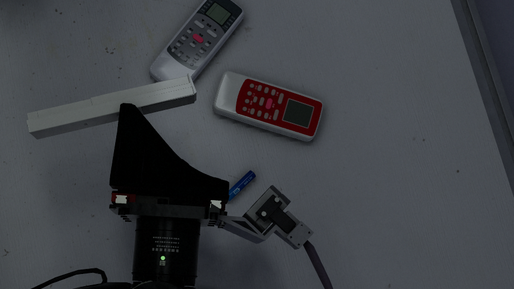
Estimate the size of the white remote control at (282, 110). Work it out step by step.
True size ~ 12.8 cm
Opposite edges: (216, 90), (319, 122)
Size in pixels = sqrt((319 - 216)**2 + (122 - 90)**2) = 108 px
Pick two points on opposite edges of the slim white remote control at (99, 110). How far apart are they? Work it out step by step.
True size ~ 15.1 cm
Opposite edges: (28, 128), (194, 87)
Size in pixels = sqrt((194 - 28)**2 + (128 - 87)**2) = 171 px
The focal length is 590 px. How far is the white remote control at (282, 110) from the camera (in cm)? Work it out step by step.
Depth = focal length * true size / size in pixels = 590 * 12.8 / 108 = 69.9 cm
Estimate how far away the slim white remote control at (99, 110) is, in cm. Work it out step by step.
Depth = focal length * true size / size in pixels = 590 * 15.1 / 171 = 52.1 cm
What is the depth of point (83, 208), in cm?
67.6
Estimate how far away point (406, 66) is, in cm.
73.5
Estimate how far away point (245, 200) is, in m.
0.690
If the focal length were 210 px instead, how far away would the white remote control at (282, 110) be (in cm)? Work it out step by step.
Depth = focal length * true size / size in pixels = 210 * 12.8 / 108 = 24.9 cm
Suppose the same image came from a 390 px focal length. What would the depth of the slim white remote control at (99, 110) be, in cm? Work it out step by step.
Depth = focal length * true size / size in pixels = 390 * 15.1 / 171 = 34.4 cm
